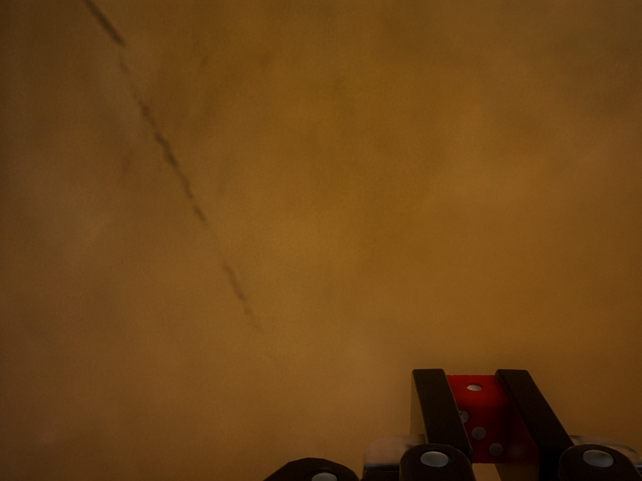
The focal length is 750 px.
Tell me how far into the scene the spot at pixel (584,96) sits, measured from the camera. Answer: Approx. 0.199 m.
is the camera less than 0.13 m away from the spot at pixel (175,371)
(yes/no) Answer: No.
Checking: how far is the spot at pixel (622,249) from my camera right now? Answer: Approx. 0.208 m.
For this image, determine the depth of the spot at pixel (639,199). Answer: Approx. 0.204 m.
